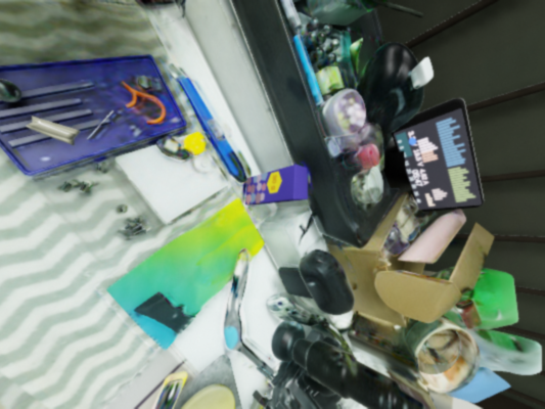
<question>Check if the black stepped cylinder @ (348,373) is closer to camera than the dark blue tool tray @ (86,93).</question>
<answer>no</answer>
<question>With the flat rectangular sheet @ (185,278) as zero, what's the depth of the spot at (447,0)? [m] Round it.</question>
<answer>around 0.07 m</answer>
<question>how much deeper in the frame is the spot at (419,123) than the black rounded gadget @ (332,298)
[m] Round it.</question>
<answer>around 0.04 m</answer>
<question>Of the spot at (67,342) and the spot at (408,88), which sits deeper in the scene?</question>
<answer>the spot at (408,88)</answer>
